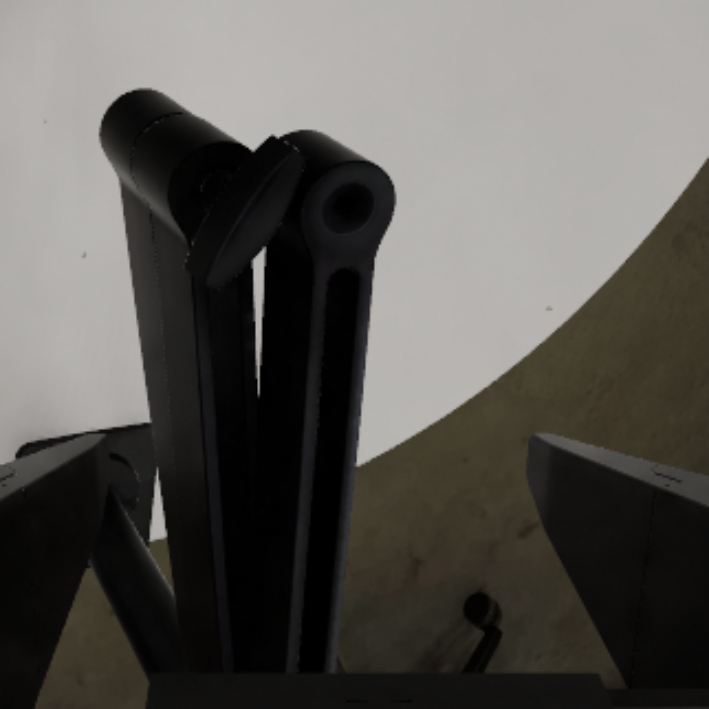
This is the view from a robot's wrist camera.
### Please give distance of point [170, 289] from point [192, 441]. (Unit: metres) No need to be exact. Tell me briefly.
A straight line from point [170, 289] to point [192, 441] would be 0.05m long.

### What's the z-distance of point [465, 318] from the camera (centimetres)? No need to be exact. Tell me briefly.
The camera sees point [465, 318] at a depth of 63cm.

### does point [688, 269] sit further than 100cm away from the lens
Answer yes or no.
yes

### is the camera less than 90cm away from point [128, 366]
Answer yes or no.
yes

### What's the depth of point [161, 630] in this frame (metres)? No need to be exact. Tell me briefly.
In this image, the depth of point [161, 630] is roughly 0.45m.

